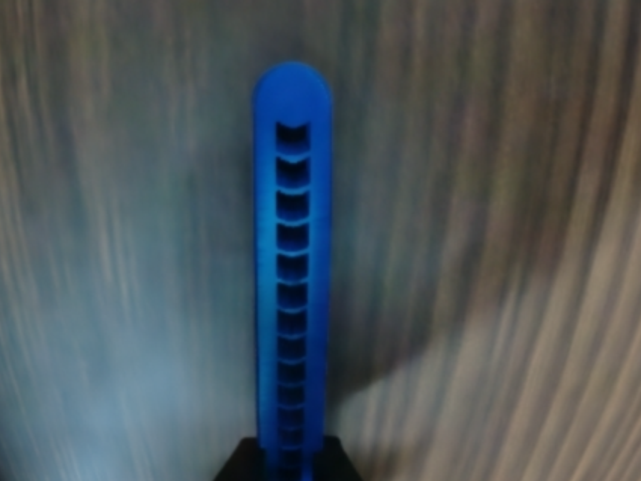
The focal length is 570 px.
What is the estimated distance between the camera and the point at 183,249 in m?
0.10

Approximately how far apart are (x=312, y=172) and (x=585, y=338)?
0.255 feet

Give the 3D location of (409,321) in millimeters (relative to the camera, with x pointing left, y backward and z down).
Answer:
(-17, -107, 15)

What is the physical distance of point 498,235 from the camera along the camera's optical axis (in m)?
0.10

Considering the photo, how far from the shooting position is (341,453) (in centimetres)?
8.9

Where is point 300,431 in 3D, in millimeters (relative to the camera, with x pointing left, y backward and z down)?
(3, -91, 32)

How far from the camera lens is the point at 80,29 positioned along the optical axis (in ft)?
0.26

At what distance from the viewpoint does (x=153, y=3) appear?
79mm

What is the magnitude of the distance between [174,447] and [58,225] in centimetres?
5.6

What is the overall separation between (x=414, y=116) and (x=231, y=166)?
0.03 m

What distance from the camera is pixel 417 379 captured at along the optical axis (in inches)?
4.44

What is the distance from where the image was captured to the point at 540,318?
0.11 meters

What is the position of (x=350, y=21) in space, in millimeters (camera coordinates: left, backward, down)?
(-5, -83, -34)

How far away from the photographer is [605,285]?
10.7 centimetres

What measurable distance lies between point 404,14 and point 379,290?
0.05m

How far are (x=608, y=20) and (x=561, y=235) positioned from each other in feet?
0.13

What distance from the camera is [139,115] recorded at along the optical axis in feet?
0.28
